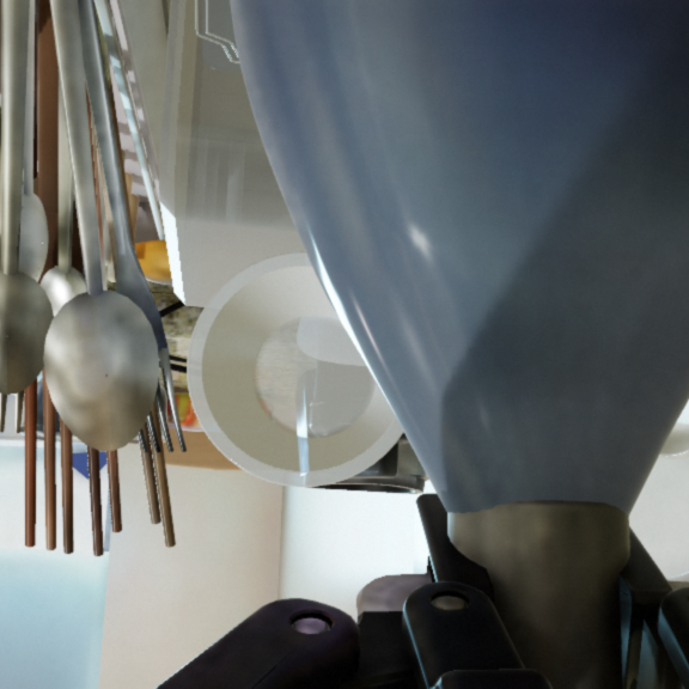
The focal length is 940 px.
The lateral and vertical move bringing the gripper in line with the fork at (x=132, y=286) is 4 in left and 0 in up.
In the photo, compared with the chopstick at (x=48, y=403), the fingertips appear lower.
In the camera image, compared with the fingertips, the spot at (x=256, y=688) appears lower.
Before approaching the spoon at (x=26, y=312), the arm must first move 6 in left and 0 in up.
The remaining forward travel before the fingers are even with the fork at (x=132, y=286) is 9 in.
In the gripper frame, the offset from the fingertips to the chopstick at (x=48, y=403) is 7 in left, 2 in down and 11 in forward.
